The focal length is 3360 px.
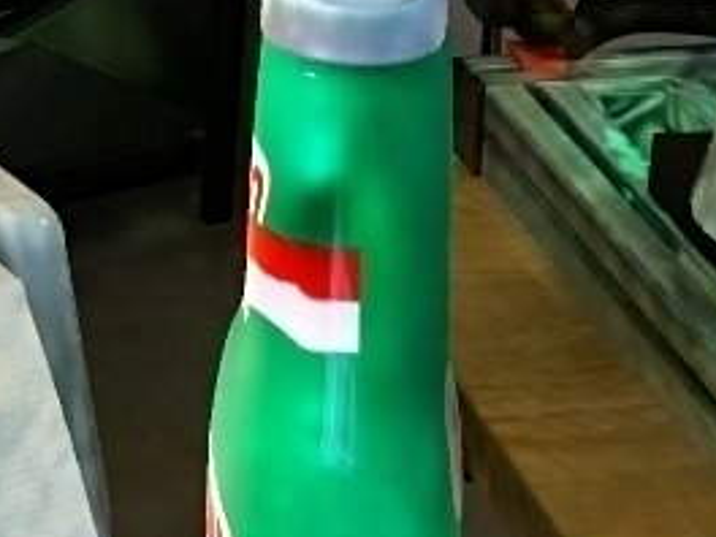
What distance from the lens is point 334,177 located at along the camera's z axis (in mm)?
584

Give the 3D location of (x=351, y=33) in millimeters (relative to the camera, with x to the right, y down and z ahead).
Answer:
(-1, -41, 584)

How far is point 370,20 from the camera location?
58.3 cm

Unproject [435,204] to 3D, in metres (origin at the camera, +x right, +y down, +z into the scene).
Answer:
(0.014, -0.011, 0.591)

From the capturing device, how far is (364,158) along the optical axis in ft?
1.918

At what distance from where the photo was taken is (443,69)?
59.7 centimetres

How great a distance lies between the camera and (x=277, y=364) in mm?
585

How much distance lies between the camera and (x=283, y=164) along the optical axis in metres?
0.589

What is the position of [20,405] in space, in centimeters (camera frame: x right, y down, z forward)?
(-8.0, 3.2, 79.2)

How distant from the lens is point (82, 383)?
2.830ft

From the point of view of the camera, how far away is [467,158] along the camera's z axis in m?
1.400

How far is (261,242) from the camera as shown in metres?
0.592
